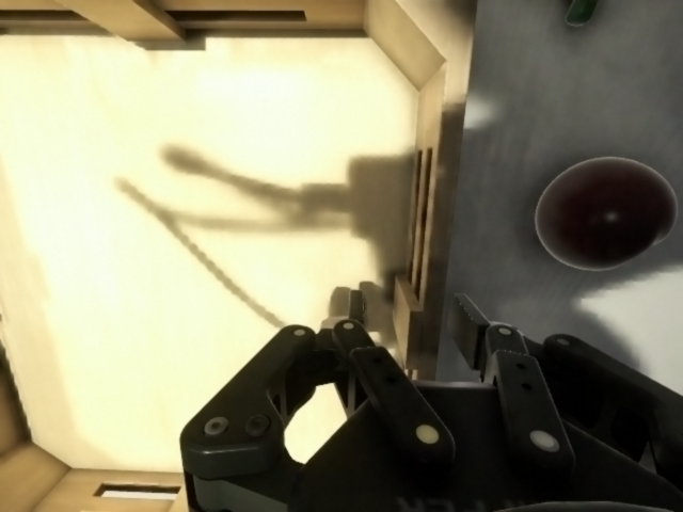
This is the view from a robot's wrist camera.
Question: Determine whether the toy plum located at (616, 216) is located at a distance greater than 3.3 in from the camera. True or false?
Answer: True.

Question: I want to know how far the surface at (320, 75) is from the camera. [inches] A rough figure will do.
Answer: About 6 in.

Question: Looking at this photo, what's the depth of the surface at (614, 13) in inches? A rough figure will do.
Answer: About 6 in.

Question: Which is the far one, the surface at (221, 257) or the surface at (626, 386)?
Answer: The surface at (221, 257).

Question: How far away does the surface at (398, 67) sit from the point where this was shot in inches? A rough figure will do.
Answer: About 6 in.

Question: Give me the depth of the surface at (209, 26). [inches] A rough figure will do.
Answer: About 6 in.

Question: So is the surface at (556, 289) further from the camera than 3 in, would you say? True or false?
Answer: True.

